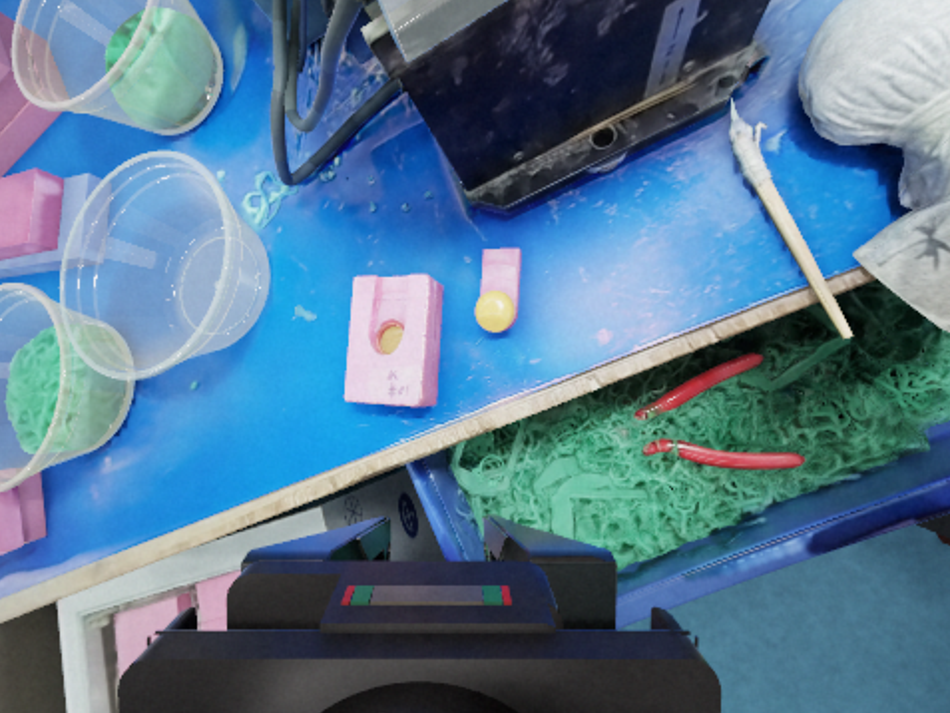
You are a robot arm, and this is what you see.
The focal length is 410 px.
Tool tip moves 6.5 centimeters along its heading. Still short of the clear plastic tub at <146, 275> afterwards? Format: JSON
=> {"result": true}
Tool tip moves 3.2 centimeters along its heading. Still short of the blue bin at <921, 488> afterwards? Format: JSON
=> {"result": true}
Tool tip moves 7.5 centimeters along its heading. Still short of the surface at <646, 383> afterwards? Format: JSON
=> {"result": true}
